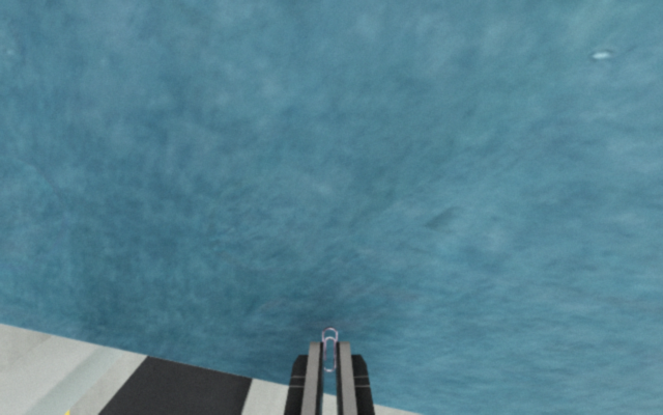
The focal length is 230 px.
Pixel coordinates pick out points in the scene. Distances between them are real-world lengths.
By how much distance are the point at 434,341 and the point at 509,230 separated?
107 mm

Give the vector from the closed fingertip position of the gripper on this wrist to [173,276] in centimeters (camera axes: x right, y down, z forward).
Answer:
(-11.8, -2.5, 6.3)

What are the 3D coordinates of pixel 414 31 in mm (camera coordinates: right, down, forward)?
(47, -99, 130)

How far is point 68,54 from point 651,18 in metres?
0.331

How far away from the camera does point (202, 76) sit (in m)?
0.136

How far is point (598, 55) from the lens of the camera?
0.441 ft

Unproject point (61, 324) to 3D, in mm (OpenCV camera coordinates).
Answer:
(-216, 93, 184)

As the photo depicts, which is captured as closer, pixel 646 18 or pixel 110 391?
pixel 646 18

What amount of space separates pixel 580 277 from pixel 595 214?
0.051 m

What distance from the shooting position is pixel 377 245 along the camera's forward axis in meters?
0.167

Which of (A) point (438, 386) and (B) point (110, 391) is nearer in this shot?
(A) point (438, 386)

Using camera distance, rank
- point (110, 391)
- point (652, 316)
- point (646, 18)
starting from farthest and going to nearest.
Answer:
point (110, 391), point (652, 316), point (646, 18)

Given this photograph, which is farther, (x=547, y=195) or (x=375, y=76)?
(x=547, y=195)

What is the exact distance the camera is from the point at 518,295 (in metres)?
0.180

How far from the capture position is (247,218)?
16.1 cm

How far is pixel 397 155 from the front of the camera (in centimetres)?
14.9

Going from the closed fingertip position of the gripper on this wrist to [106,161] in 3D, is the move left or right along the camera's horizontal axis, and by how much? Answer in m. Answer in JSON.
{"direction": "left", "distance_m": 0.145}

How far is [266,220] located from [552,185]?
196 millimetres

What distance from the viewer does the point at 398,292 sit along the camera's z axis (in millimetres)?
178

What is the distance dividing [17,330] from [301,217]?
1.822 m

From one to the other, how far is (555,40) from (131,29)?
0.241 m

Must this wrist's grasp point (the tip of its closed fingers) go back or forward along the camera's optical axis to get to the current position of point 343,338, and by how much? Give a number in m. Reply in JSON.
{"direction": "forward", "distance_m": 0.080}

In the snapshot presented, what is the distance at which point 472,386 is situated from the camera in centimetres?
20.6

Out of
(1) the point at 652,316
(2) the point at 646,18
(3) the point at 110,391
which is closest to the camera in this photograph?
(2) the point at 646,18

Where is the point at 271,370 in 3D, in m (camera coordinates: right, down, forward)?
(-0.052, 0.141, 0.199)

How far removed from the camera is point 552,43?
0.132m

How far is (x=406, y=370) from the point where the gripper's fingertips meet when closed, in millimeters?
129
